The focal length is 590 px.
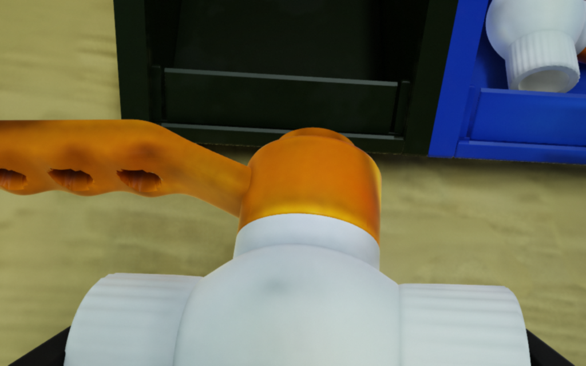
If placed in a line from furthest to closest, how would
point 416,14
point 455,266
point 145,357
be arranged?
point 455,266 → point 416,14 → point 145,357

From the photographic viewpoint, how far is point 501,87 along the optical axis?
0.925ft

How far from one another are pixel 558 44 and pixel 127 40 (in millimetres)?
176

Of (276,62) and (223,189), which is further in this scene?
(276,62)

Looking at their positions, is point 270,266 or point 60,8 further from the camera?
point 60,8

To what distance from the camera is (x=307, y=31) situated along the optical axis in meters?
0.286

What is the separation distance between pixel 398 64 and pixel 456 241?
0.079 m

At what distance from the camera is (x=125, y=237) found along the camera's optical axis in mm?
242

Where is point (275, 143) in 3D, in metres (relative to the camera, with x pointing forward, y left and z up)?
(0.111, 0.003, 0.007)

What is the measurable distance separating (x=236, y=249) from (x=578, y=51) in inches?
9.02

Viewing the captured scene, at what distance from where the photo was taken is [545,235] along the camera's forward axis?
256 mm

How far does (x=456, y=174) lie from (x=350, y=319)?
0.194 m

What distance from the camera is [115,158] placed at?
0.394ft

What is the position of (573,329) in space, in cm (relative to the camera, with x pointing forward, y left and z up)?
(24.1, -11.5, -6.0)

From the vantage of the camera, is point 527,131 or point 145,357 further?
point 527,131

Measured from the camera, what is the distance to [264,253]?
0.094m

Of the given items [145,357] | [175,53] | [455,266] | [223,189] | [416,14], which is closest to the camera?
[145,357]

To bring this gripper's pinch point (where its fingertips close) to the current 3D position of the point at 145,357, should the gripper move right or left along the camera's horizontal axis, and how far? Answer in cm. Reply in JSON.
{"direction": "left", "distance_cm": 2.4}

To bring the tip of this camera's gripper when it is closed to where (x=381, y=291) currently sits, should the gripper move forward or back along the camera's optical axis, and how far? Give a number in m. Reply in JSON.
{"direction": "back", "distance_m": 0.022}

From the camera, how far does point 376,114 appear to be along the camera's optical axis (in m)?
0.232

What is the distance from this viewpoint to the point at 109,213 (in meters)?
0.246

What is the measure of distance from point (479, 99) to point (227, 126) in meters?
0.099

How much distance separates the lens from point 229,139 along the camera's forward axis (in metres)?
0.232

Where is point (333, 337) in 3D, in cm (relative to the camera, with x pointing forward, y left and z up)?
(8.2, -0.6, -2.1)

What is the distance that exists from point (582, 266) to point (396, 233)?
0.265 feet

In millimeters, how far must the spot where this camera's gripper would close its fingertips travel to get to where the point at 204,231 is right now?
139

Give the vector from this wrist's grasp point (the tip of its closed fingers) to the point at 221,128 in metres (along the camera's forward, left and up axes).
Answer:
(0.117, 0.029, 0.051)
